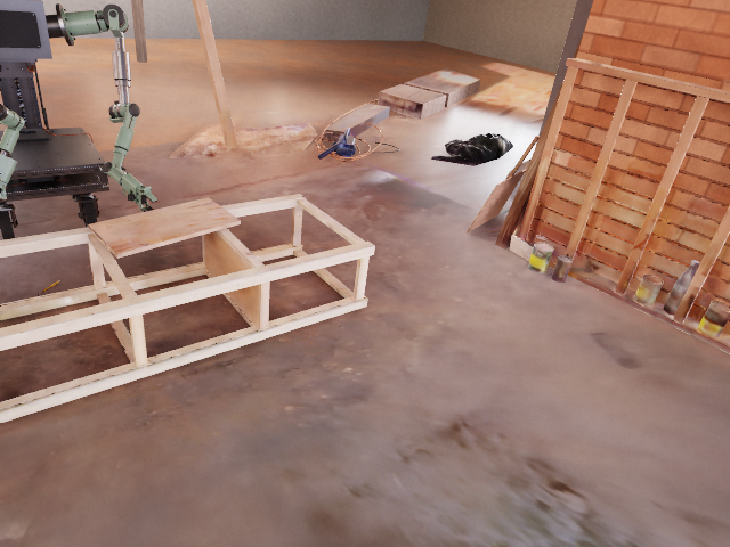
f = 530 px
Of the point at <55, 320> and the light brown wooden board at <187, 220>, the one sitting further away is the light brown wooden board at <187, 220>.
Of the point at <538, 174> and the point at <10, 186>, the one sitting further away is the point at <538, 174>.
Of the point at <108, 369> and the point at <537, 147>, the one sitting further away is the point at <537, 147>.
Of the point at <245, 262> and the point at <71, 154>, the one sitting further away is the point at <71, 154>.
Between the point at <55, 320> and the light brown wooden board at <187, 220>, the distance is 0.73m.
